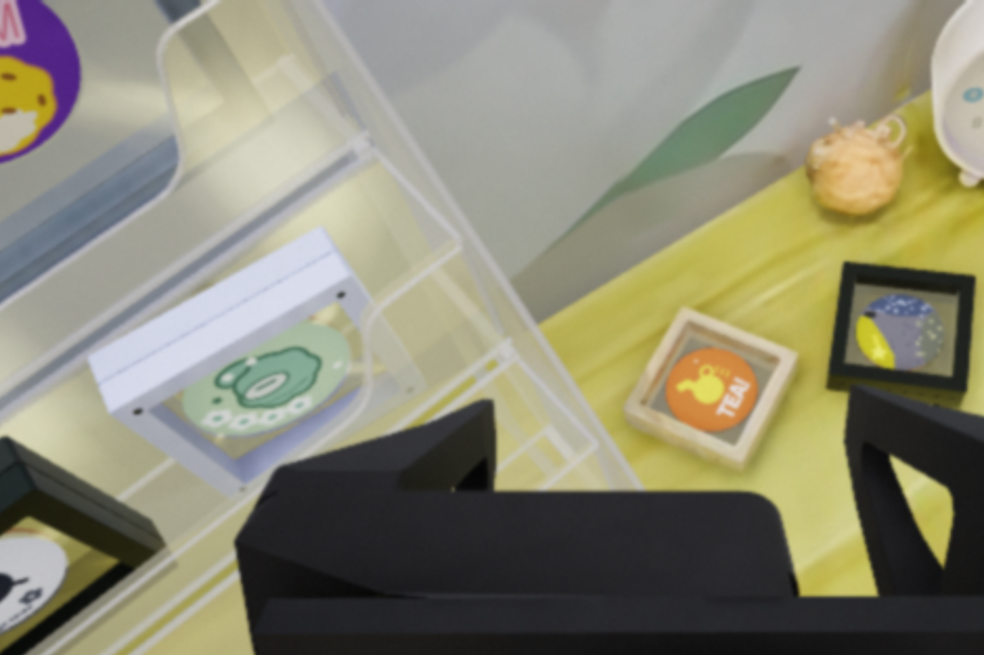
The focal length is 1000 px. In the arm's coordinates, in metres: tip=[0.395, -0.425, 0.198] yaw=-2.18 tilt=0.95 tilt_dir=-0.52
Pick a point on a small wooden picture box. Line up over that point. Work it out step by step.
Small wooden picture box: at (725, 398)
Spot straight below the gripper: (711, 627)
Error right in the image ≈ 0.010 m
Error up in the image ≈ 0.129 m
Image right, in the arm's axes = (cos(yaw), sin(yaw)) = (cos(-2.18), sin(-2.18)) = (-0.572, -0.820)
Image up, in the arm's axes = (-sin(yaw), cos(yaw)) = (0.820, -0.572)
Move = error right × image right + error up × image up = 0.010 × (-0.572, -0.820) + 0.129 × (0.820, -0.572) = (0.100, -0.082) m
New position = tip + move = (0.395, -0.425) + (0.100, -0.082) = (0.495, -0.507) m
Length of the move = √(0.100² + (-0.082)²) = 0.129 m
Lined up before moving (within 0.02 m)? 0.129 ≥ 0.02, so no
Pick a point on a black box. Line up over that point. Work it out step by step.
Black box: at (884, 329)
Spot straight below the gripper: (711, 627)
Error right in the image ≈ 0.094 m
Error up in the image ≈ 0.163 m
Image right, in the arm's axes = (cos(yaw), sin(yaw)) = (cos(-2.18), sin(-2.18)) = (-0.572, -0.820)
Image up, in the arm's axes = (-sin(yaw), cos(yaw)) = (0.820, -0.572)
Move = error right × image right + error up × image up = 0.094 × (-0.572, -0.820) + 0.163 × (0.820, -0.572) = (0.080, -0.170) m
New position = tip + move = (0.395, -0.425) + (0.080, -0.170) = (0.475, -0.595) m
Length of the move = √(0.080² + (-0.170)²) = 0.188 m
Lined up before moving (within 0.02 m)? 0.188 ≥ 0.02, so no
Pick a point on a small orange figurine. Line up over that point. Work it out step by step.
Small orange figurine: at (857, 168)
Spot straight below the gripper: (711, 627)
Error right in the image ≈ 0.086 m
Error up in the image ≈ 0.247 m
Image right, in the arm's axes = (cos(yaw), sin(yaw)) = (cos(-2.18), sin(-2.18)) = (-0.572, -0.820)
Image up, in the arm's axes = (-sin(yaw), cos(yaw)) = (0.820, -0.572)
Move = error right × image right + error up × image up = 0.086 × (-0.572, -0.820) + 0.247 × (0.820, -0.572) = (0.153, -0.212) m
New position = tip + move = (0.395, -0.425) + (0.153, -0.212) = (0.548, -0.637) m
Length of the move = √(0.153² + (-0.212)²) = 0.261 m
Lined up before moving (within 0.02 m)? 0.261 ≥ 0.02, so no
